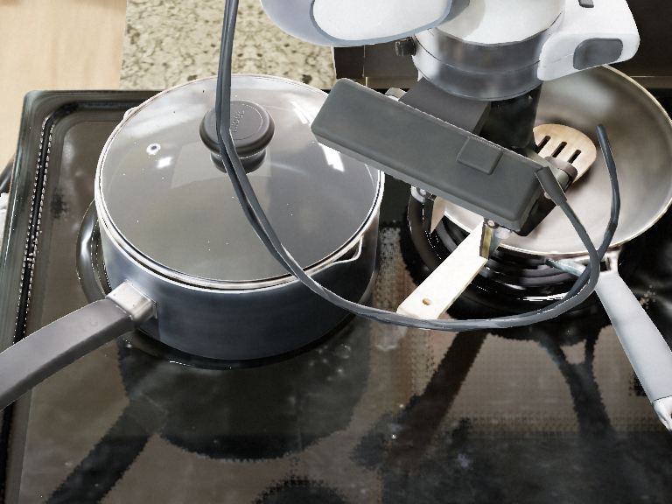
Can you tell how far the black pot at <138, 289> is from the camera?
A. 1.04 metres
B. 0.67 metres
A
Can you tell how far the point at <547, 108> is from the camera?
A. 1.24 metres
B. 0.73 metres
A
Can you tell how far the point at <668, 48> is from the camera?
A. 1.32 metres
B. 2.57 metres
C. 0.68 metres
A
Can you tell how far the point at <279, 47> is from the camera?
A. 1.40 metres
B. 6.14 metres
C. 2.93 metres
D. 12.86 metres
A
